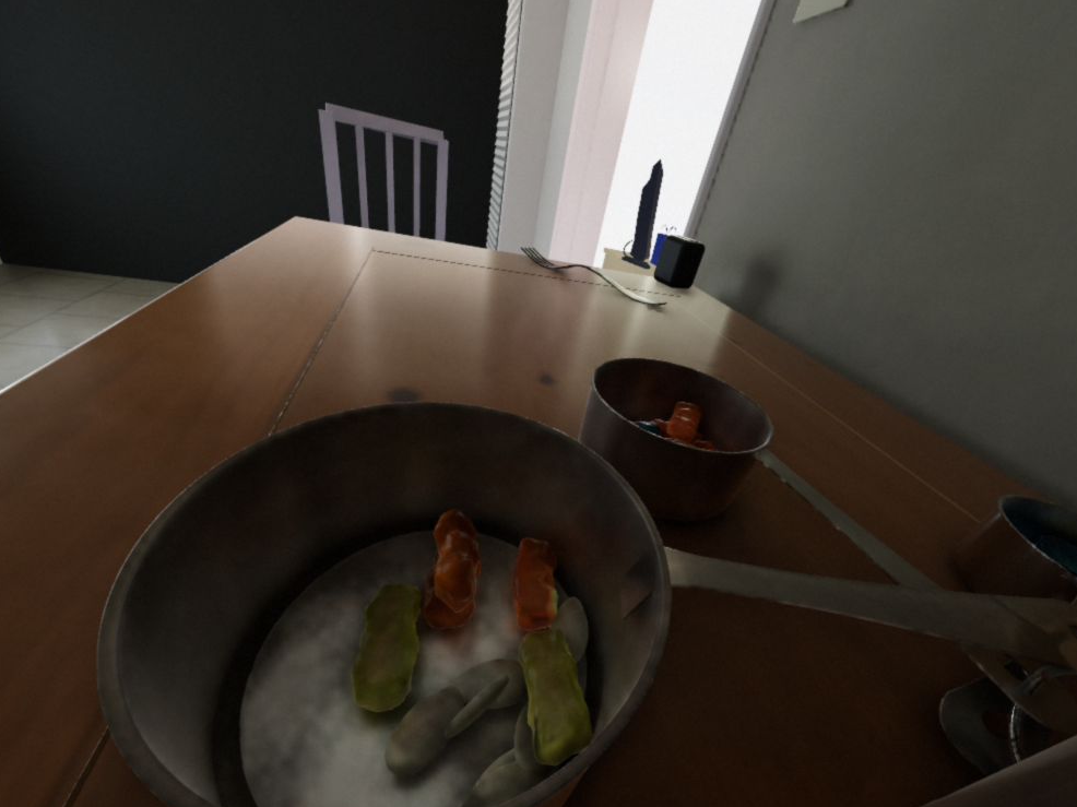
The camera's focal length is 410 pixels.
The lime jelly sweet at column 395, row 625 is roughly 12 millimetres across.
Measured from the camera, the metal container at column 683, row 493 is 140 millimetres away.
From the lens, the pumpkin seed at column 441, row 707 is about 82 millimetres away.
